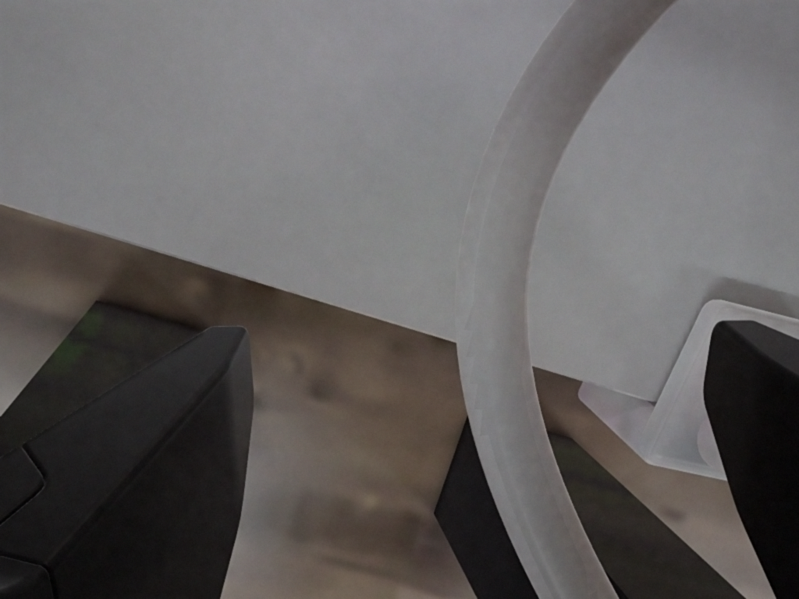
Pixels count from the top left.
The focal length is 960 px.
Identify whether the point at column 168, row 13 is left or right of the gripper in the image.
Measured against the claw, the point at column 168, row 13 lies left.
Identify whether the point at column 508, row 48 is left or right of the gripper in the image.
Measured against the claw, the point at column 508, row 48 lies right.
Would moving the gripper 50 cm in its pointing direction leave it still before the point at column 508, row 48?
No
